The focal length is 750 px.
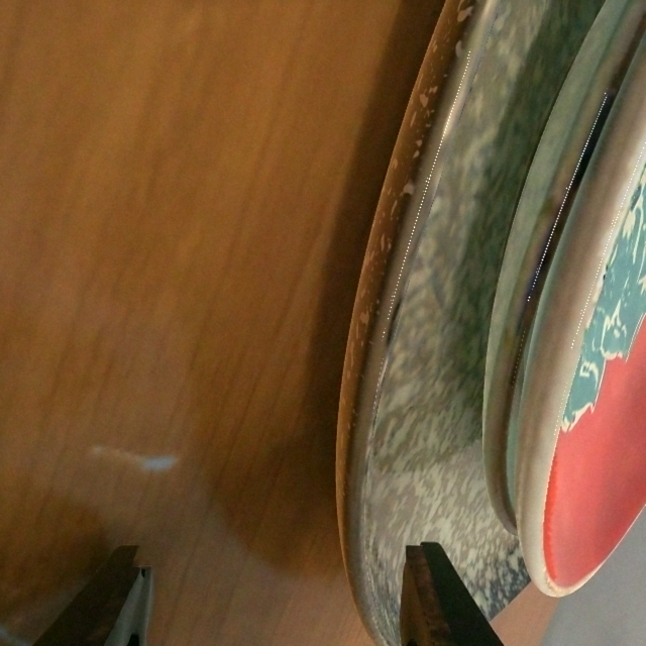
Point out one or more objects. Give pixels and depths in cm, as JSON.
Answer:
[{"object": "green plate", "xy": [566, 143], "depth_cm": 12.7}]

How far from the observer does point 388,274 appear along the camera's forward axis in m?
0.11

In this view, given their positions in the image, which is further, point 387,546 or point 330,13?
point 387,546

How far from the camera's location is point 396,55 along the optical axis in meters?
0.13

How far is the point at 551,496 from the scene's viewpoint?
196mm

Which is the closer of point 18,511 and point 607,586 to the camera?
point 18,511

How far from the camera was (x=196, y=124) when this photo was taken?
9.8 centimetres

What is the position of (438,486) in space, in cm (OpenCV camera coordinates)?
(3.1, 4.3, 19.9)

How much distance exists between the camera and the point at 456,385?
184mm

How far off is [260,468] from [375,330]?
45 millimetres

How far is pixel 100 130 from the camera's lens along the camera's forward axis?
87mm

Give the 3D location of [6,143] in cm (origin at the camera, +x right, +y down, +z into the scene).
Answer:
(-3.3, -1.9, 7.9)

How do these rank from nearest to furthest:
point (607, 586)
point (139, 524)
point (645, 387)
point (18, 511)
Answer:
1. point (18, 511)
2. point (139, 524)
3. point (645, 387)
4. point (607, 586)

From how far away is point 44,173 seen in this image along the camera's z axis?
3.29 inches

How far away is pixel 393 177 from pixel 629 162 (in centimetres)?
3.7

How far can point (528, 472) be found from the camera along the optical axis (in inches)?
5.58

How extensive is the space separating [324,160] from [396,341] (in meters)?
0.04

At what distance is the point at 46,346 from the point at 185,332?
23 millimetres
